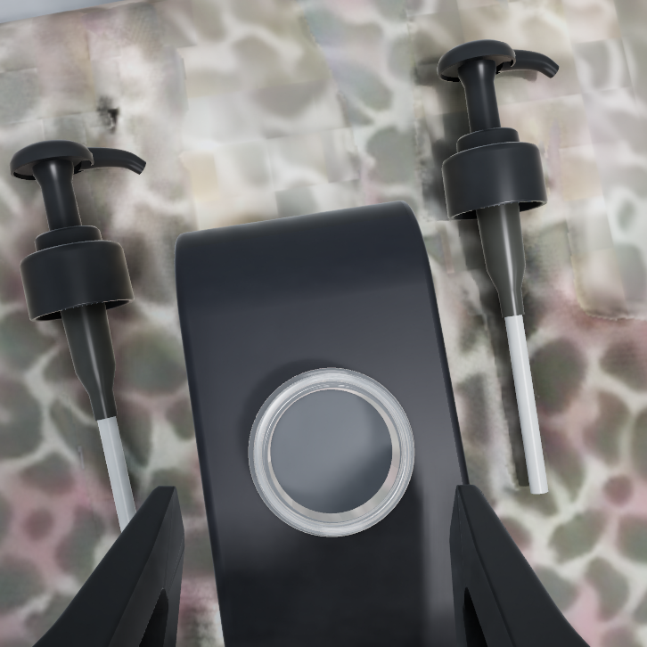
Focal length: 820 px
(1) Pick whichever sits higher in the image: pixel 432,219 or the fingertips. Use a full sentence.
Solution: Pixel 432,219 is higher in the image.
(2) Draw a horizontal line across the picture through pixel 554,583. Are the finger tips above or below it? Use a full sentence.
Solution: In the picture, the finger tips are above pixel 554,583.
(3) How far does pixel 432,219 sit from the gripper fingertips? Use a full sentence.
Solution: The gap from the gripper tips to pixel 432,219 is around 15.6 cm.
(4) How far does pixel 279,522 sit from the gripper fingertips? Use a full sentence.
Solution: The gap from the gripper tips to pixel 279,522 is around 2.3 cm.
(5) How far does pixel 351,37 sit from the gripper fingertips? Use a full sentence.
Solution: The gap from the gripper tips to pixel 351,37 is around 19.2 cm.
